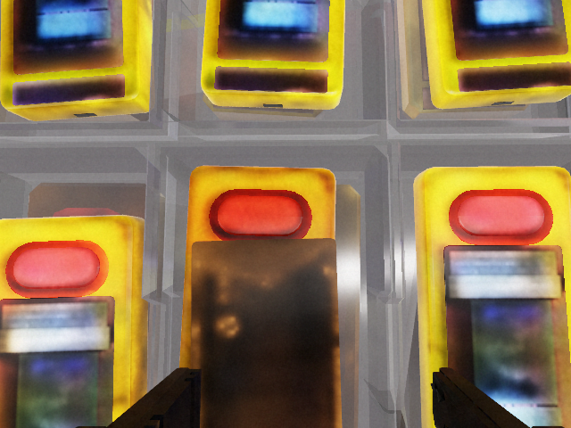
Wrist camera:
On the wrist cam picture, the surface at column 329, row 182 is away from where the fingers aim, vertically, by 0.067 m up.
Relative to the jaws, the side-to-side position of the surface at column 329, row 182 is 0.007 m right.
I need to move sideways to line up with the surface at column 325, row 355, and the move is 0.005 m right.
